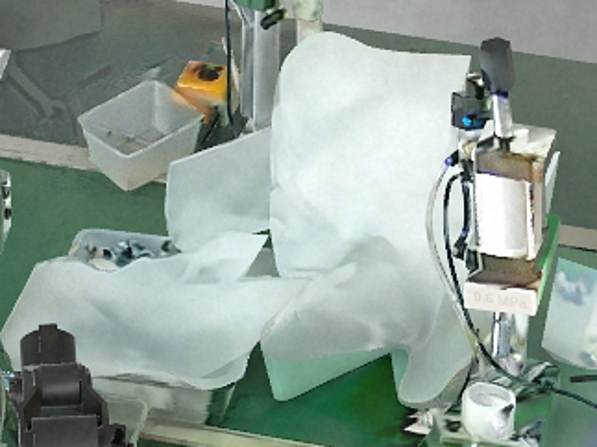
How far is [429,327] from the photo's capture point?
3903 millimetres

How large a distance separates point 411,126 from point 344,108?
9.8 cm

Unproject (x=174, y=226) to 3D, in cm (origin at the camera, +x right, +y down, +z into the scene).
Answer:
(-14.7, 0.3, 401.4)

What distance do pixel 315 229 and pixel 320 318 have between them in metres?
0.140

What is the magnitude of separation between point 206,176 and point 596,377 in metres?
0.544

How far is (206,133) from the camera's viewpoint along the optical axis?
4299 millimetres

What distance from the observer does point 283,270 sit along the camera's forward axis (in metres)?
3.896

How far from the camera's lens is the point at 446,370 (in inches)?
148.90

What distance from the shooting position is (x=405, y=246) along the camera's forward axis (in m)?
3.881

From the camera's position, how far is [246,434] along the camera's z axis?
3.766 m

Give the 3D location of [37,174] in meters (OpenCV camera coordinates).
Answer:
(-0.327, -0.061, 4.240)

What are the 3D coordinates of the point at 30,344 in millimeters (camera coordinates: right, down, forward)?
(-273, 123, 3436)

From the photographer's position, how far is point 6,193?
358.5cm

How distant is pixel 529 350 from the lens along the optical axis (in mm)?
3932

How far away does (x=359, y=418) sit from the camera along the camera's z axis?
3.810 metres
